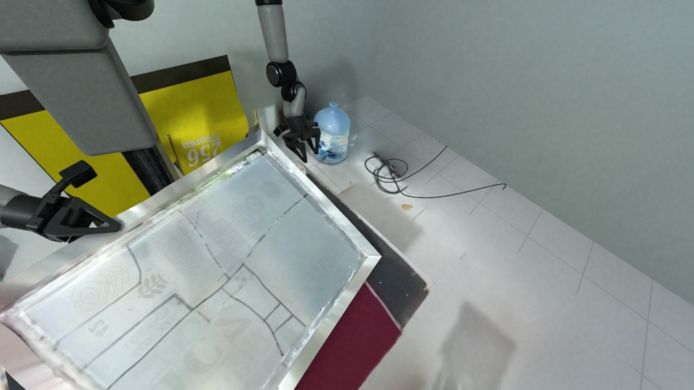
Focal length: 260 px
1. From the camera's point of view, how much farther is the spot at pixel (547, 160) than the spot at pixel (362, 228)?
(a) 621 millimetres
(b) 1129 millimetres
b
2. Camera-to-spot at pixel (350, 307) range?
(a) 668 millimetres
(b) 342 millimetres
a
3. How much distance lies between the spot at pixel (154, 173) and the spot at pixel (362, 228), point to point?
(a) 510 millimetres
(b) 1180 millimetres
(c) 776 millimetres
c
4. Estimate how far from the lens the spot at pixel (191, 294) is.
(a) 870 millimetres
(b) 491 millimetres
b
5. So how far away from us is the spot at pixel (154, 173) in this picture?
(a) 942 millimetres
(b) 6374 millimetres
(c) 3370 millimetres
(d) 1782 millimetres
a
